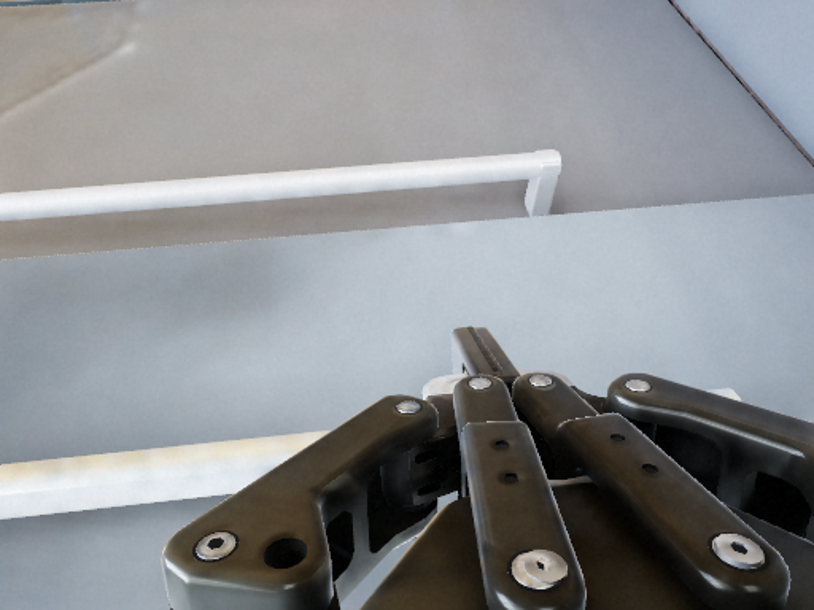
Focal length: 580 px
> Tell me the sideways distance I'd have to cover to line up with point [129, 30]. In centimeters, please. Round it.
Best guess: 19 centimeters to the left.
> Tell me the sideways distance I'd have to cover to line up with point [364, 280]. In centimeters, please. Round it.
Best guess: 3 centimeters to the left.
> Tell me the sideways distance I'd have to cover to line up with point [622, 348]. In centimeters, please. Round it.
Best guess: 7 centimeters to the right.
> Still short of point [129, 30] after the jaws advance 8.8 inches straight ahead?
Yes
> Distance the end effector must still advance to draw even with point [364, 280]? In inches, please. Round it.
Roughly 3 inches.
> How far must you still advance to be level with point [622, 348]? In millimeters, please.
Something like 37 millimeters.
